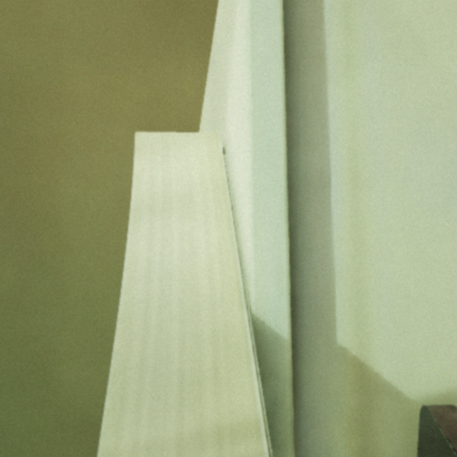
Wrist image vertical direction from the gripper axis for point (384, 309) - up
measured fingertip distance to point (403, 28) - 11.2 centimetres
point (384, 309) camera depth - 19.7 centimetres
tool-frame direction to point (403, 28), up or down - up
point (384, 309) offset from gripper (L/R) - right: 4.7 centimetres
